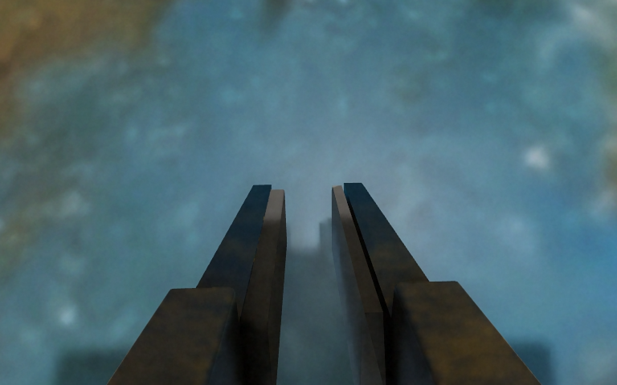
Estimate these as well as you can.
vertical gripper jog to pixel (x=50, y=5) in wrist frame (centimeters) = up by 6
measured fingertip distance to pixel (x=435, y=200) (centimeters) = 6
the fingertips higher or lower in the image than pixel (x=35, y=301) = higher
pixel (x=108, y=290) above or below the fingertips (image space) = below
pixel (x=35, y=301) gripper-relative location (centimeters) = left by 10; down by 5; forward by 3
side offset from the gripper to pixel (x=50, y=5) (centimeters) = left by 11
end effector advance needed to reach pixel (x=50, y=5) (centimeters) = 9
